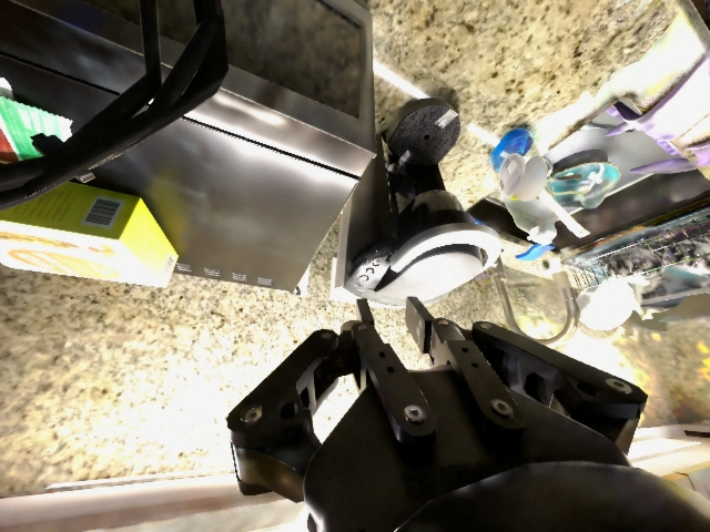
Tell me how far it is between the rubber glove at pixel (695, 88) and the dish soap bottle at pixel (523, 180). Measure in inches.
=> about 11.5 inches
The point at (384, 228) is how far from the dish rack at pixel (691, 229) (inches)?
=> about 40.0 inches
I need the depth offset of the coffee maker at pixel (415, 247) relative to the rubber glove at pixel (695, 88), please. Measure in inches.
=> about -3.7 inches
